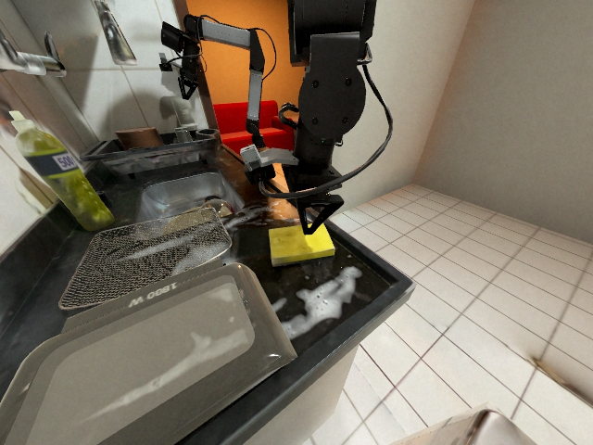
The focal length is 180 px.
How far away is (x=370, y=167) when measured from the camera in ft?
6.274

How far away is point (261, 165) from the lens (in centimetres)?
24.7

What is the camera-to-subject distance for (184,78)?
73.6 centimetres

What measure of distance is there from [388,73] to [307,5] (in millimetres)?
1791

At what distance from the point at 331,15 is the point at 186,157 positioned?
75.6 centimetres

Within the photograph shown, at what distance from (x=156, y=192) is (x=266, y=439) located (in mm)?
814

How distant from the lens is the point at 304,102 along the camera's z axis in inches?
6.12

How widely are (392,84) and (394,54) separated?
0.198 m

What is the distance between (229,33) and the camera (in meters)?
0.736

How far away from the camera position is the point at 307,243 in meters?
0.341

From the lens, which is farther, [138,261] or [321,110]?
[138,261]

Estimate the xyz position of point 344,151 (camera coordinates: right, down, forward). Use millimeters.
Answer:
(422, -627, 1620)

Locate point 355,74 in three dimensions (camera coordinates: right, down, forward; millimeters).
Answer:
(46, -116, 143)

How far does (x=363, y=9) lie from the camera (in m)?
0.171

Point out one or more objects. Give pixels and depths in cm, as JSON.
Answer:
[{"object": "green detergent bottle", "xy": [40, 151], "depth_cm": 34.1}, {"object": "yellow sponge", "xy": [292, 241], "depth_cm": 34.6}, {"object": "dark grey dish rack", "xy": [170, 157], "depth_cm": 72.1}]

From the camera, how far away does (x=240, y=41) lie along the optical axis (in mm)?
753

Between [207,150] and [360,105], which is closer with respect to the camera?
[360,105]

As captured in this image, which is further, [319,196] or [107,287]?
[107,287]
